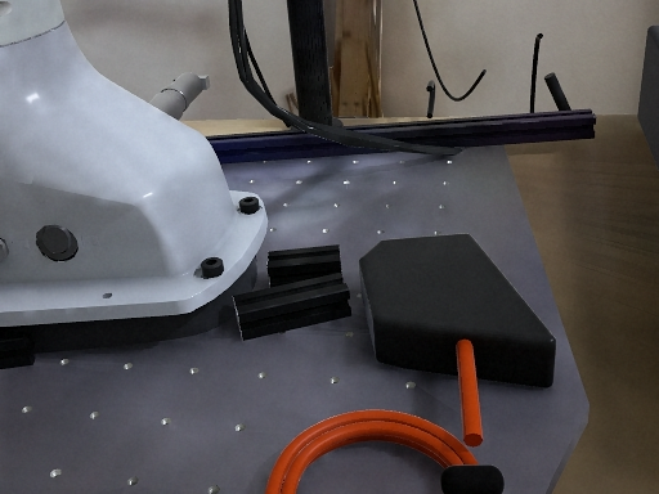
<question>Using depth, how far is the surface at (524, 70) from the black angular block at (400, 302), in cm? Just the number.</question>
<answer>101.1</answer>
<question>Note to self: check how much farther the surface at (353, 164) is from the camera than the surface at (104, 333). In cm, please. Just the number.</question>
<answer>20.1</answer>
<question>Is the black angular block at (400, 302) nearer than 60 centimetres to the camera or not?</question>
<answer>Yep.</answer>
